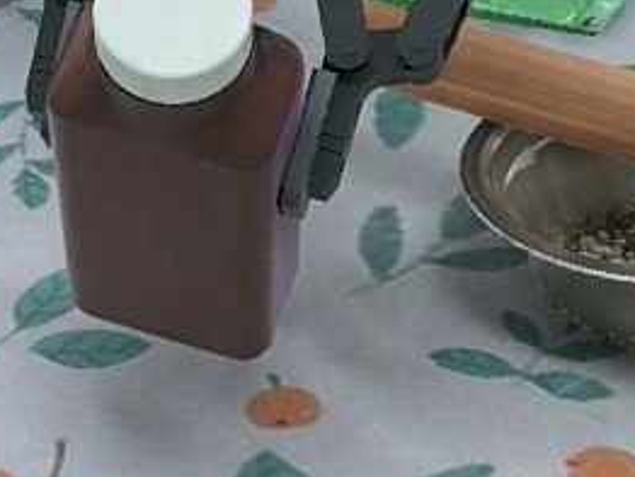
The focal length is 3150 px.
> farther from camera: the dark purple juice bottle at <219, 158> than the steel bowl at <536, 170>? Answer yes or no.
no
> How far into the scene is pixel <473, 69>, counting from the camera in meters? A rough figure will do.
It's about 0.97 metres away.
> How far back from the lens is pixel <338, 240> in meters? A rough figure will do.
Depth: 1.01 metres.
> Looking at this photo, would you say pixel <8, 279> is nearer to the camera than pixel <209, 136>? Answer yes or no.
no
> At what distance from the camera does pixel <37, 371> appear in meters? A rough figure will do.
0.95 metres from the camera.
> Let me know the depth of pixel <575, 272>. Use meters. A rough figure will do.
0.93 metres or so.
> Could you estimate how far pixel <456, 407> is from the camera in meters? A rough figure will do.
Maybe 0.93 metres.
